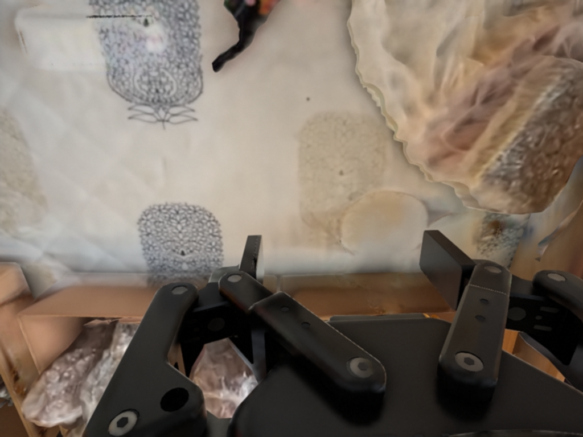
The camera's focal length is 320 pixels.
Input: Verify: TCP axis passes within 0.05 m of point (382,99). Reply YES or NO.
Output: NO
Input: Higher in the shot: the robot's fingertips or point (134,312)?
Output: the robot's fingertips
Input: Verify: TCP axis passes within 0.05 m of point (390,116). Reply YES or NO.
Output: NO
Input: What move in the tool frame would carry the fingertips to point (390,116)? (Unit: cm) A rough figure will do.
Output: 6 cm to the right, 5 cm up and 12 cm forward
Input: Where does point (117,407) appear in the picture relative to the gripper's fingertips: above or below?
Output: below
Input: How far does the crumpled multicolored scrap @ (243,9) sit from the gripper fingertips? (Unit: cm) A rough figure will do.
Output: 18 cm
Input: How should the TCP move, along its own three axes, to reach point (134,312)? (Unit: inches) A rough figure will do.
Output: 7 in to the left, 5 in down and 4 in forward
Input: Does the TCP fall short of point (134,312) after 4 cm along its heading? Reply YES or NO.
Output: YES
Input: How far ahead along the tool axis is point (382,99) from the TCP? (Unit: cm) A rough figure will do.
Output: 12 cm
